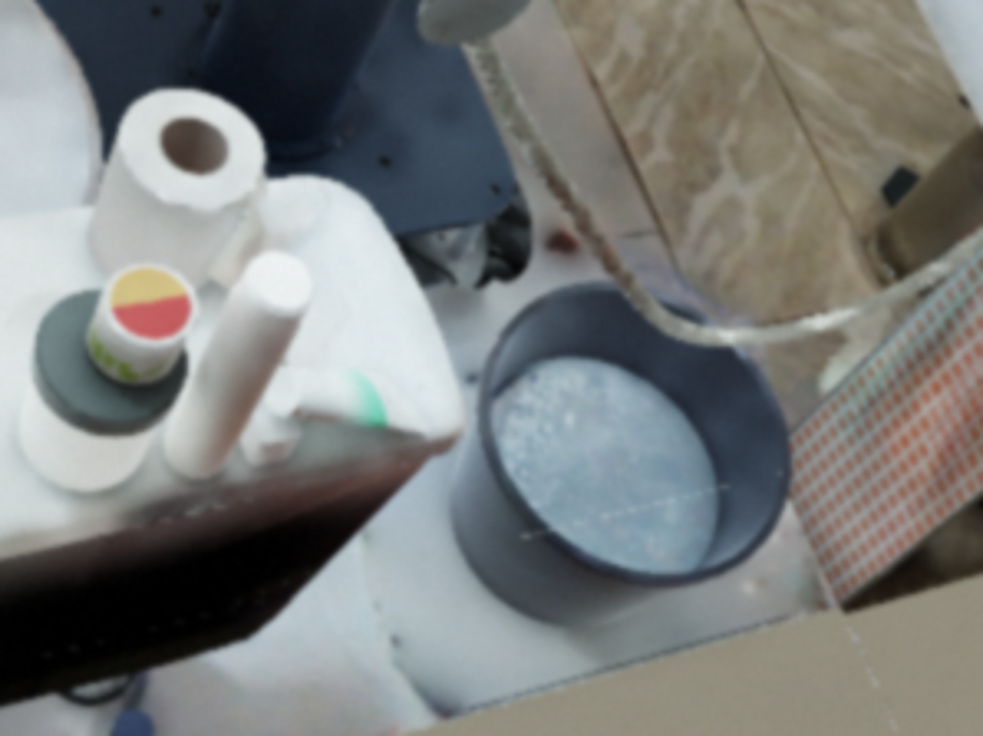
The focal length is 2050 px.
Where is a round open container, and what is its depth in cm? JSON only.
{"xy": [588, 361], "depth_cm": 231.4}
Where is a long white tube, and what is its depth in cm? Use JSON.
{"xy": [255, 358], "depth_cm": 118.8}
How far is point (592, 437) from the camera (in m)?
2.261
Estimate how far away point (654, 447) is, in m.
2.284
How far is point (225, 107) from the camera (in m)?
1.331
